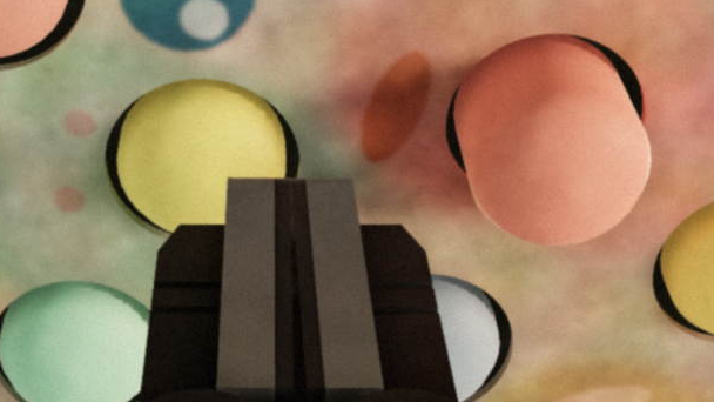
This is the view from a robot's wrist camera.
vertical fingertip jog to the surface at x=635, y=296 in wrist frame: Down 2.0 cm.
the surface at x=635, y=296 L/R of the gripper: Right.
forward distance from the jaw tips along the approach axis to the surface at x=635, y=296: 2.5 cm.
